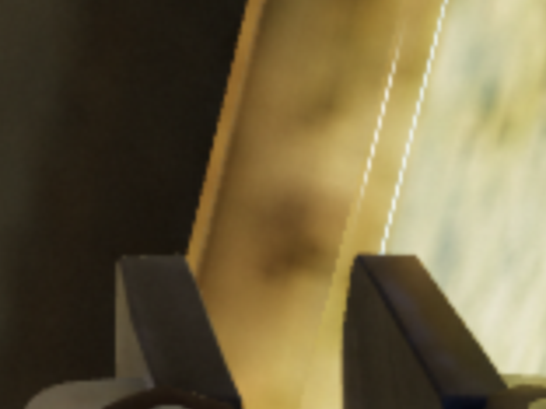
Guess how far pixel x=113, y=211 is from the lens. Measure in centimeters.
50.4
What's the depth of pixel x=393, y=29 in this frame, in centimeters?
27.1
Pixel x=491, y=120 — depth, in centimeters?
30.7
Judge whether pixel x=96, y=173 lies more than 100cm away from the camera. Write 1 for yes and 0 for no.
0
